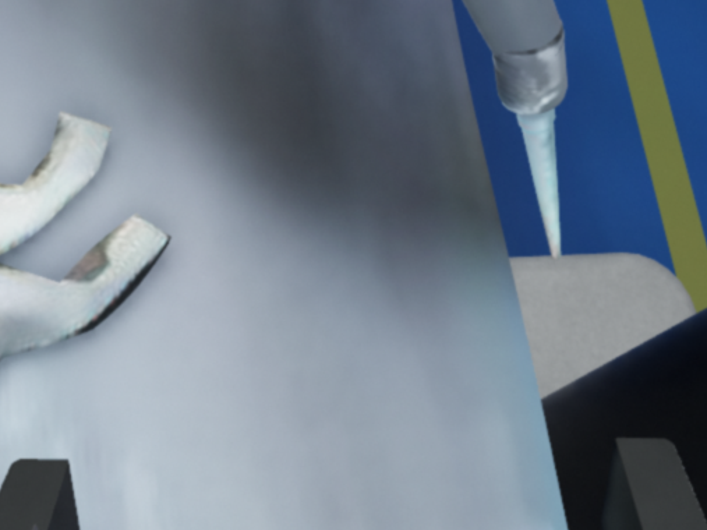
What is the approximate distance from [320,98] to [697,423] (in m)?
0.161

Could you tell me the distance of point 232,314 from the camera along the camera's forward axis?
322 mm

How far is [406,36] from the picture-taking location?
373mm

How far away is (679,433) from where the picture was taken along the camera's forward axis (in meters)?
0.372

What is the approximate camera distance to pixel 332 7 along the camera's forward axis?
369 millimetres

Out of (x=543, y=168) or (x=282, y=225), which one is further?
(x=282, y=225)

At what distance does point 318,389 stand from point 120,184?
8.4 cm

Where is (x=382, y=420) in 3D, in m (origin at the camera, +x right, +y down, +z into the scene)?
(0.008, 0.045, 0.324)

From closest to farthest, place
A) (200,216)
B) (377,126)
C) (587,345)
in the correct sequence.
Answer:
1. (200,216)
2. (377,126)
3. (587,345)

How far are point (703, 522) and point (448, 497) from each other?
194 millimetres

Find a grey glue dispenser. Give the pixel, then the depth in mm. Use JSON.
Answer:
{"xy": [518, 7], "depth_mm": 256}

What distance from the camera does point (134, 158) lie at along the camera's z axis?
331 mm

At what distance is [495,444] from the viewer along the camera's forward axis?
1.086 ft

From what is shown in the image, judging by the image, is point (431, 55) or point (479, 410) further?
point (431, 55)

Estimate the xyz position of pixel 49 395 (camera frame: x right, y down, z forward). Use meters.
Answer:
(-0.082, 0.035, 0.300)

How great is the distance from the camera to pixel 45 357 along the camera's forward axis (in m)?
0.304

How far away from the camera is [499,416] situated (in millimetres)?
334
